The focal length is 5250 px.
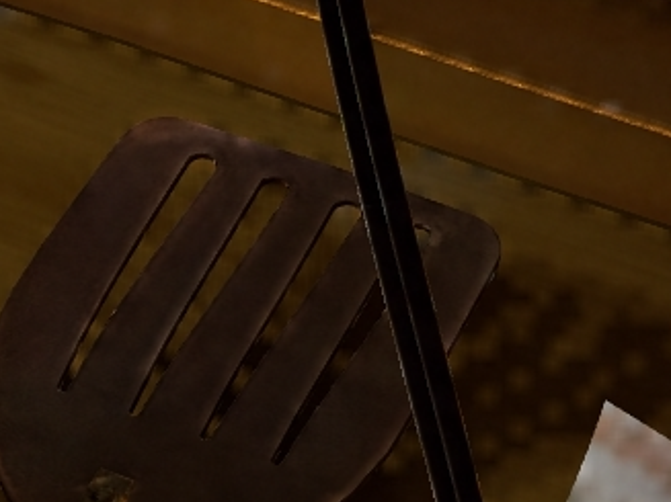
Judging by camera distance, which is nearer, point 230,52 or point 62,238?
point 62,238

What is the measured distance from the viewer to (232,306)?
0.846 metres

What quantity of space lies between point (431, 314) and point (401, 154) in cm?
28.9

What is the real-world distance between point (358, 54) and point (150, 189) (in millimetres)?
229

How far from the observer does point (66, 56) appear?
0.961 metres

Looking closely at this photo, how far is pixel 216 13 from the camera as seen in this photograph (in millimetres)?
949

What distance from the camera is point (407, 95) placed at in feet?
3.056

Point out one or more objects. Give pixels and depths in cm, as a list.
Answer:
- black power cord (407, 332): 64.6 cm

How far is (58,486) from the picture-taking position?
32.43 inches

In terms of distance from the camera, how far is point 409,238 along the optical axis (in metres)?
0.642

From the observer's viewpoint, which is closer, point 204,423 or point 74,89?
point 204,423

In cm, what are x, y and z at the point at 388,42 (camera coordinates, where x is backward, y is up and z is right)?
(-92.9, 3.7, 0.9)

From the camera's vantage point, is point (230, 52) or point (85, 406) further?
point (230, 52)

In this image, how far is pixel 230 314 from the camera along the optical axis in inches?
33.27

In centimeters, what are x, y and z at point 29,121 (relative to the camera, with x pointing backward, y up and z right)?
(-94.0, 2.3, -5.5)

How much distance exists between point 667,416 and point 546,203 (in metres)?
0.070

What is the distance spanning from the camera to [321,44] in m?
0.938
